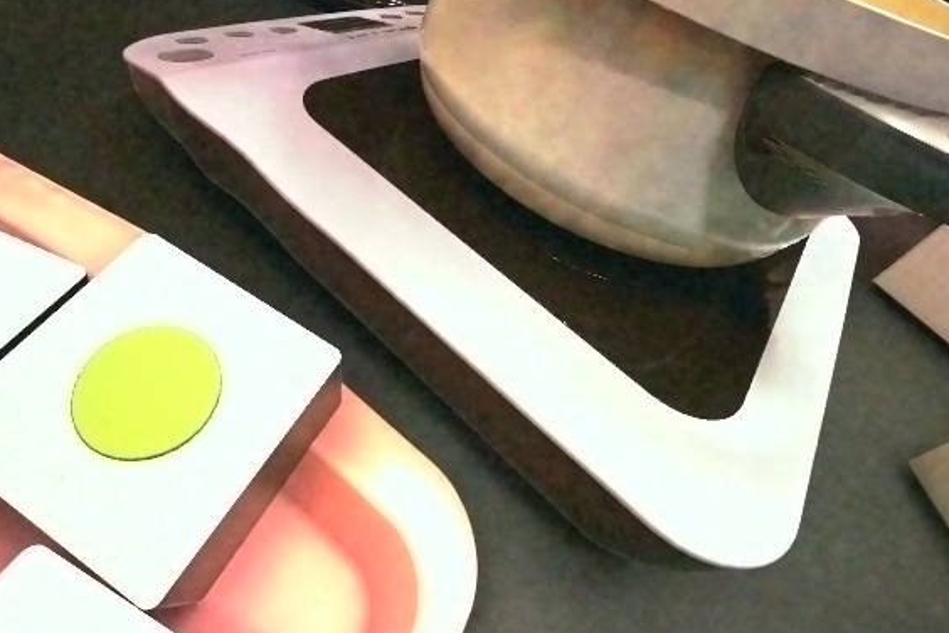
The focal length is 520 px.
Prompt: Please work out how wide the sushi slice at (x=153, y=460) is. (Unit: meters)
Response: 0.041 m

